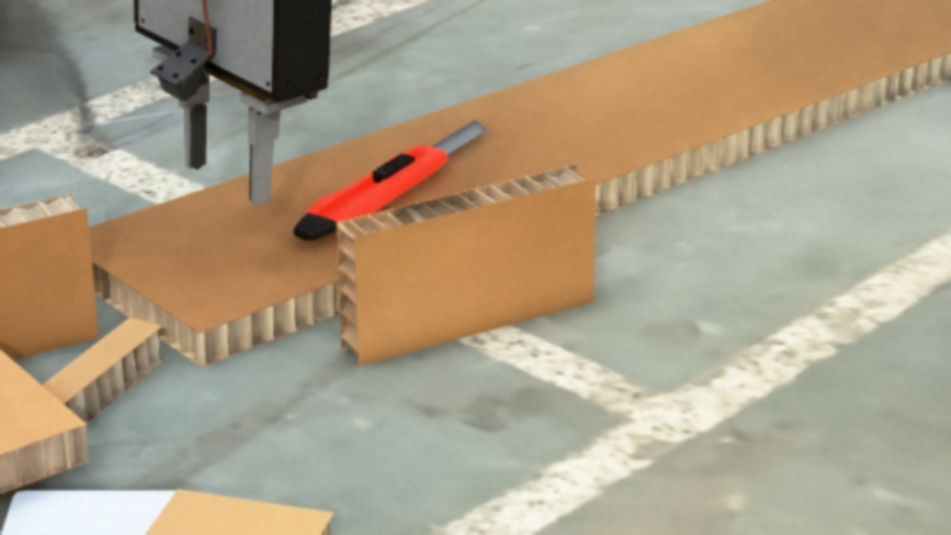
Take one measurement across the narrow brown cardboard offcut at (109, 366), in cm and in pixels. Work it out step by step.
Actual size ≈ 3.6 cm
Opposite edges: (93, 345), (127, 389)
Apparent size = √((127 − 93)² + (389 − 345)²) = 56 px
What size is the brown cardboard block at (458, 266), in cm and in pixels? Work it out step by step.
Actual size ≈ 18.4 cm
Opposite edges: (338, 296), (594, 234)
Apparent size = √((594 − 338)² + (296 − 234)²) = 263 px
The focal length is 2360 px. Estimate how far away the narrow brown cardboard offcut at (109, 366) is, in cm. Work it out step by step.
Depth = focal length × actual size ÷ apparent size = 2360 × 3.6 ÷ 56 = 151.7 cm
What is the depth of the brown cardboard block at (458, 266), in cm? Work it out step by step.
Depth = focal length × actual size ÷ apparent size = 2360 × 18.4 ÷ 263 = 165.1 cm
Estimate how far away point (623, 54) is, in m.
1.955
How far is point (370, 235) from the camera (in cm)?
151.1
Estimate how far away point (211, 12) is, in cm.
153.9
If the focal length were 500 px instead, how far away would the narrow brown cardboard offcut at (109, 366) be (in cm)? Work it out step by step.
Depth = focal length × actual size ÷ apparent size = 500 × 3.6 ÷ 56 = 32.1 cm
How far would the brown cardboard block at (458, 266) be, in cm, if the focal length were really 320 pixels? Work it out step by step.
Depth = focal length × actual size ÷ apparent size = 320 × 18.4 ÷ 263 = 22.4 cm
